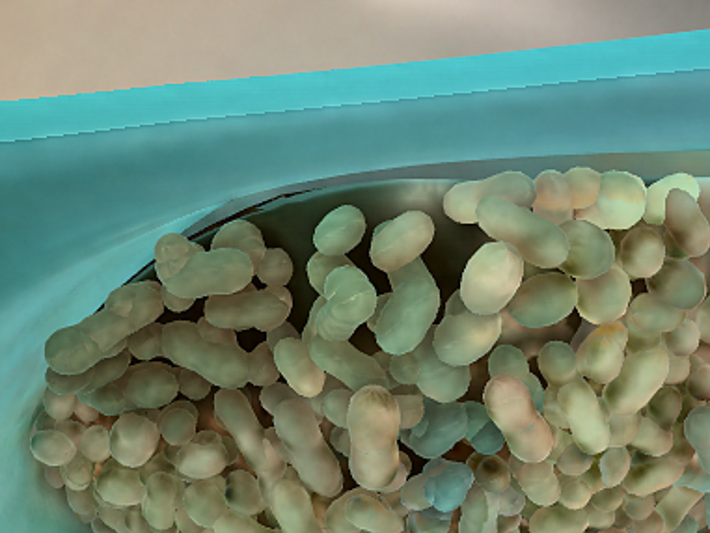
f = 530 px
Operator: Which of the two, pixel [436, 364] or pixel [278, 300], is further from the camera?
Robot: It would be pixel [278, 300].
Operator: Where along the depth axis is pixel [407, 250], counting from the camera?
Robot: I'd say 138 mm.
Operator: the depth at pixel [196, 261]?
Robot: The camera is 150 mm from pixel [196, 261].
Operator: What's the camera's distance to pixel [41, 349]?
Robot: 166 mm from the camera.
